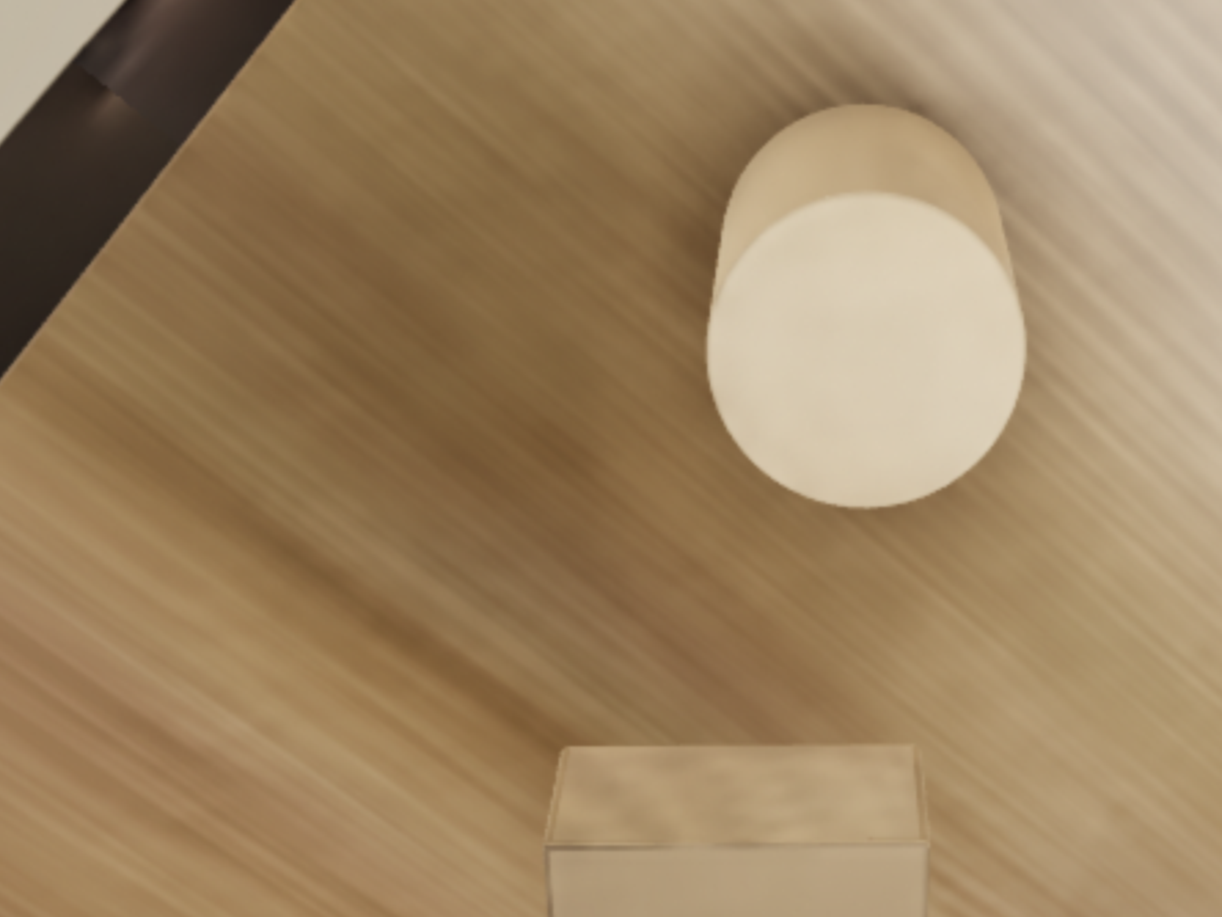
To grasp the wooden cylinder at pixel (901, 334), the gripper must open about 27 millimeters.
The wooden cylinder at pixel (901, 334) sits 188 millimeters from the camera.
